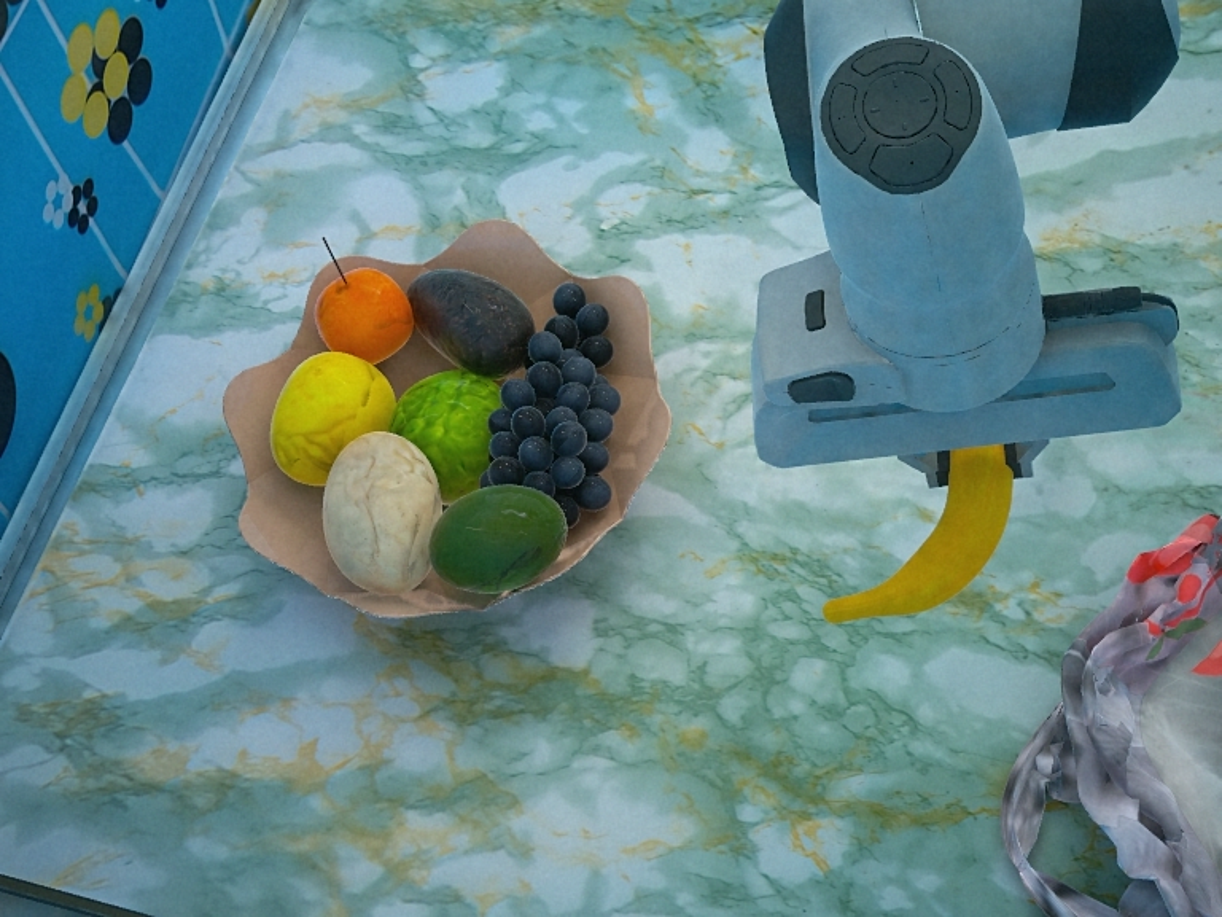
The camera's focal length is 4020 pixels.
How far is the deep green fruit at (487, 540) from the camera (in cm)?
211.0
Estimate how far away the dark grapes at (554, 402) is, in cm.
219.6
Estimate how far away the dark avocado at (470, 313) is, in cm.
220.9
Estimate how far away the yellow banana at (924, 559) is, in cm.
195.9
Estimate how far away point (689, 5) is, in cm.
236.4
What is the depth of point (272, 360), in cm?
221.5
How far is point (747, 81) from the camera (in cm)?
232.5
